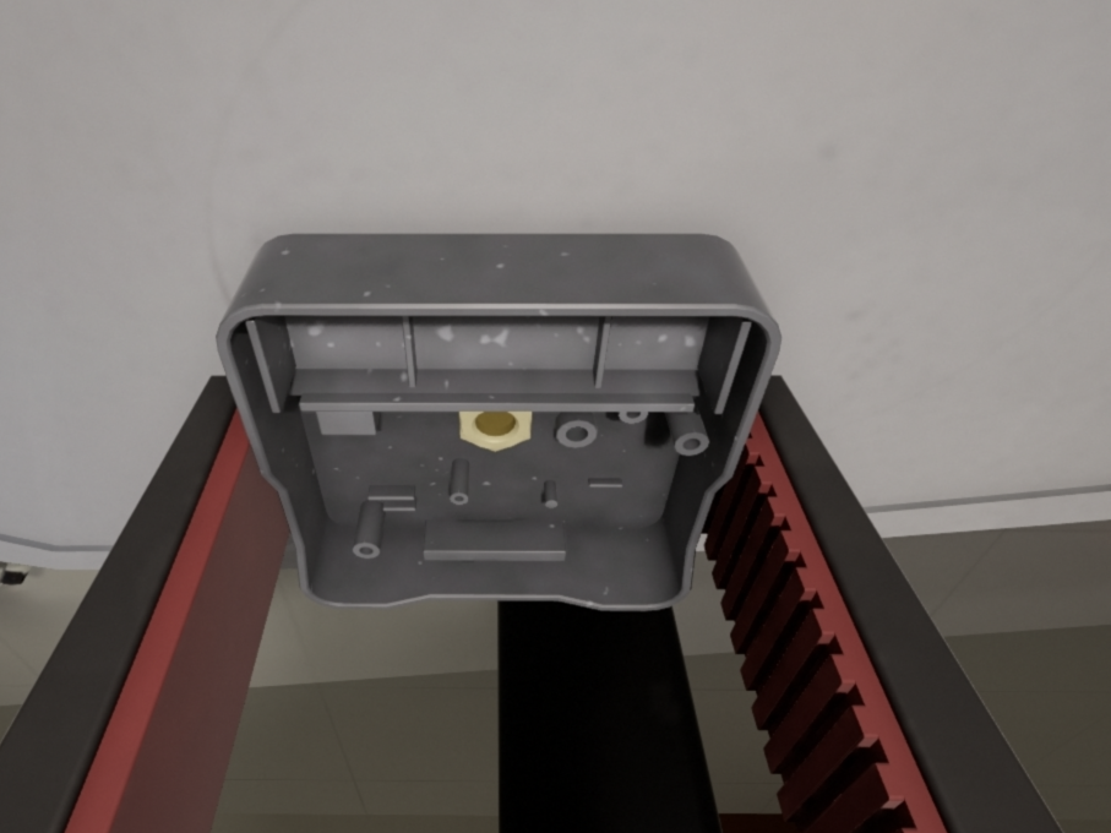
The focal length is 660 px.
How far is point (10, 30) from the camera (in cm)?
7.3
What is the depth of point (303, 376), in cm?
7.9
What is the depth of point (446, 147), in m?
0.082
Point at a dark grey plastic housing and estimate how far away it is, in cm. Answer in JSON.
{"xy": [382, 480], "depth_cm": 9.9}
